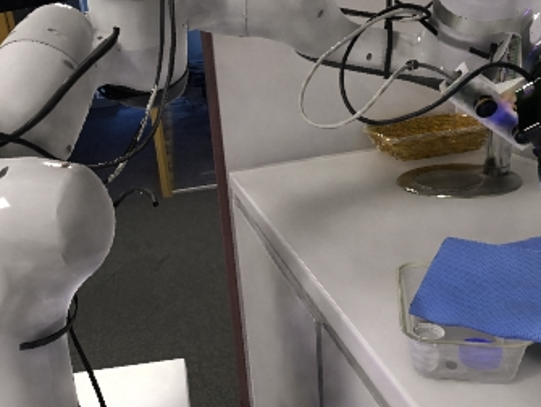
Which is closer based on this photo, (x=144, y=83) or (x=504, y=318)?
(x=504, y=318)

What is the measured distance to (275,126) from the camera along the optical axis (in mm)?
1329

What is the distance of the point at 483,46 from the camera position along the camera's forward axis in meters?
0.678

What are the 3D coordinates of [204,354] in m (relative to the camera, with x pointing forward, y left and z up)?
(2.160, 0.269, -0.607)

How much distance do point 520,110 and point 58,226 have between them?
0.423m

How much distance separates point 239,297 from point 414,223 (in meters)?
0.628

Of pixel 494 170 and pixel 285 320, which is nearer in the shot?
pixel 285 320

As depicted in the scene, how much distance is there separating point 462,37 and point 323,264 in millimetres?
339

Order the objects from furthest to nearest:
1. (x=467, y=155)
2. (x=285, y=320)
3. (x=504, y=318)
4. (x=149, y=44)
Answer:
(x=467, y=155)
(x=285, y=320)
(x=149, y=44)
(x=504, y=318)

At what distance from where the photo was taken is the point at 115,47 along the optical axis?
0.612 meters

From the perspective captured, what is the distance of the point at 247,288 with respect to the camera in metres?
1.308

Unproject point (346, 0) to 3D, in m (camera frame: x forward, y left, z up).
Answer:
(1.288, -0.160, 0.446)

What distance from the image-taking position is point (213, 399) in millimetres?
1894

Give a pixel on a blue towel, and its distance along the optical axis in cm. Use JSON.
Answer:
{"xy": [519, 275], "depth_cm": 59.7}

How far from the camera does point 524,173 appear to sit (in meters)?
1.146

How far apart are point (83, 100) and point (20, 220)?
8.06 inches

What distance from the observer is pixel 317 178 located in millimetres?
1225

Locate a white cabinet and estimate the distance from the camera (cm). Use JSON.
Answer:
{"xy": [270, 281], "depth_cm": 103.3}

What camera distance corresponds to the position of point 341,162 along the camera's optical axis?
133.2 cm
